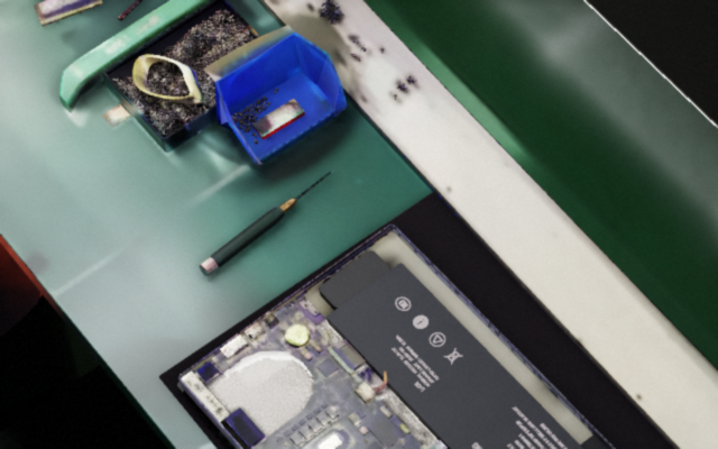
the tape roll at (192, 99) camera depth - 2.5 m.
the blue screw bin at (265, 57) depth (from camera) - 2.5 m.
the dark screwdriver at (221, 254) depth - 2.5 m.
the point at (491, 310) distance to camera - 2.4 m.
the point at (114, 34) camera range - 2.6 m.
the point at (221, 51) z distance from camera - 2.6 m.
range to the point at (252, 342) - 2.4 m.
measured distance the point at (114, 34) to the point at (459, 431) - 0.6 m.
